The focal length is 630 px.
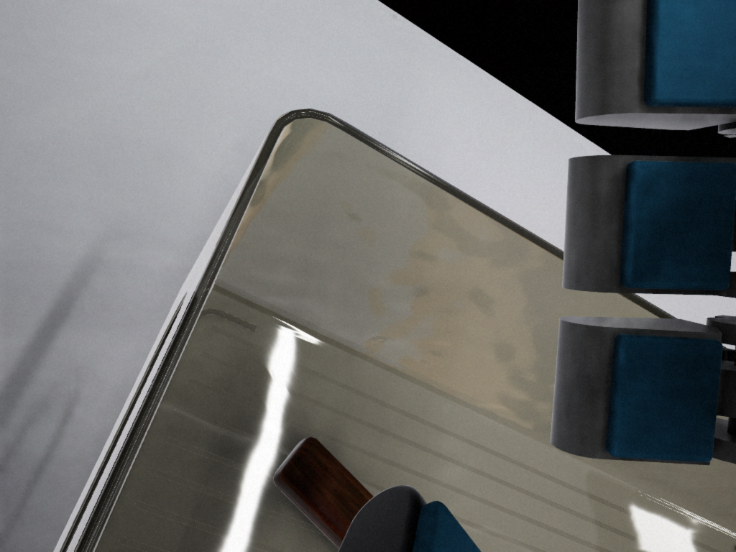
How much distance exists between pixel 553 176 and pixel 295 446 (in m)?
0.186

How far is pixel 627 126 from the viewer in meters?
0.118

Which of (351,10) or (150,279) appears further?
(351,10)

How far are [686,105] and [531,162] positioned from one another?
0.188m

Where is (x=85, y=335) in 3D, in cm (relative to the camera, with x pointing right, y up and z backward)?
(-7.2, -1.5, -16.0)

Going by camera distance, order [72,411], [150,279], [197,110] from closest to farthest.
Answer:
[72,411]
[150,279]
[197,110]

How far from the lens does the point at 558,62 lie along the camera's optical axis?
1.358 metres

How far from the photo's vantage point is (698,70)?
101 millimetres

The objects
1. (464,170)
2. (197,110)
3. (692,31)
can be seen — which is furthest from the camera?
(464,170)

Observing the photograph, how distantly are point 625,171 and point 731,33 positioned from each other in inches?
1.02

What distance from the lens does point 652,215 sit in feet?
0.355

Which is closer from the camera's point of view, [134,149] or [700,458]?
[700,458]

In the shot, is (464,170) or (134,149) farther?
(464,170)

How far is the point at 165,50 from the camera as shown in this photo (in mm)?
211

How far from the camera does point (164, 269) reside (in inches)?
7.02

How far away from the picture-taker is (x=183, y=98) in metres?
0.206

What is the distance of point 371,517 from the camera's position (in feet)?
0.355

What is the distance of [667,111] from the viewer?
10.3 centimetres

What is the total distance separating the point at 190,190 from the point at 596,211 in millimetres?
126

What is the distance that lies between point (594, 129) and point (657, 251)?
1.498m

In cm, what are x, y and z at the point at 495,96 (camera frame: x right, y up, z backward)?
(6.0, 8.4, -29.5)

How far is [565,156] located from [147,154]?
7.79 inches

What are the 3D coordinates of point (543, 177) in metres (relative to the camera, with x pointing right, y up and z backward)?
(0.080, 0.045, -0.287)
